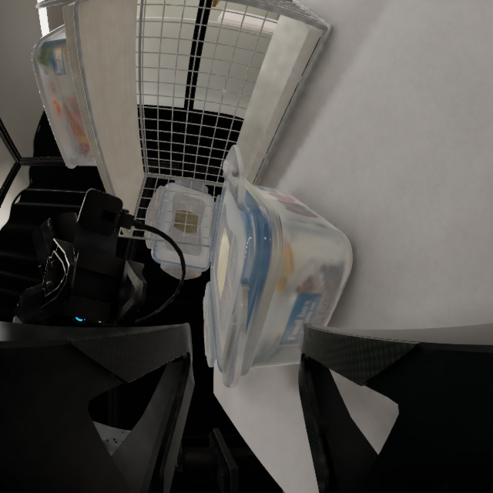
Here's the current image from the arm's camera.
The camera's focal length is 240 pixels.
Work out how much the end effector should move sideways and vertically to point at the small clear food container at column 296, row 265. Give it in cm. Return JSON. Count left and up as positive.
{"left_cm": -2.0, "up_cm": 2.5}
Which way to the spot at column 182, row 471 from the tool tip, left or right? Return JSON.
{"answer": "left"}
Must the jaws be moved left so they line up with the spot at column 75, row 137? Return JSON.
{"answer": true}
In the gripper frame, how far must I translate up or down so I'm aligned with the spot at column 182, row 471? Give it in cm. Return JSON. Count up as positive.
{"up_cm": -37.5}
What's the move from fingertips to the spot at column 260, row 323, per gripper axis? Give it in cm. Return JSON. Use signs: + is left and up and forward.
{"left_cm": -0.7, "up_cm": 0.1, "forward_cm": 1.5}
